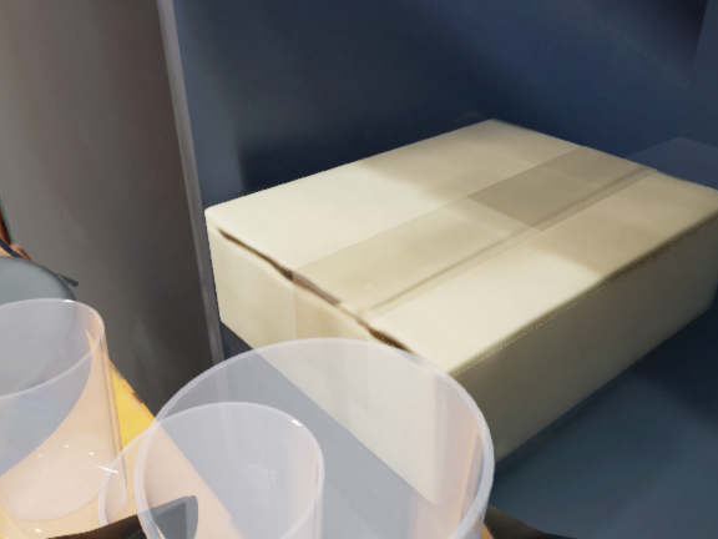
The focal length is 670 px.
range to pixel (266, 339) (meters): 0.305
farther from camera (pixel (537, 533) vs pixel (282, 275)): pixel (282, 275)
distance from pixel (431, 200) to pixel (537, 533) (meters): 0.236
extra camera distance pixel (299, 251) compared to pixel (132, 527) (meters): 0.181
